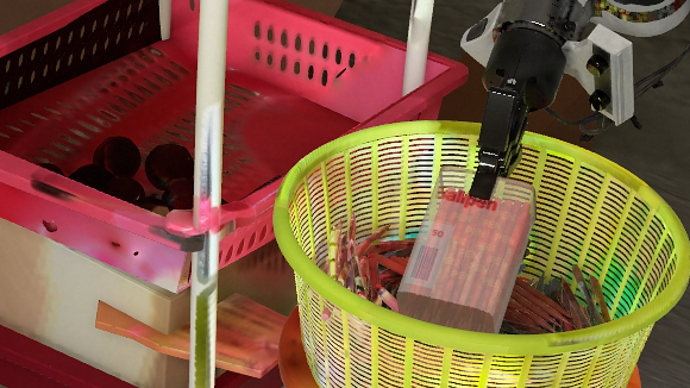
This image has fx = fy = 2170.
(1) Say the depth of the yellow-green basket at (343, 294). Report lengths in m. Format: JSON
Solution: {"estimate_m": 2.01}
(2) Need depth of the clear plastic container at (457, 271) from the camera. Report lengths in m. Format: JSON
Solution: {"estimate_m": 2.05}
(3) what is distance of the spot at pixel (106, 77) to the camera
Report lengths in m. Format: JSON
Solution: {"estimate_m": 2.70}
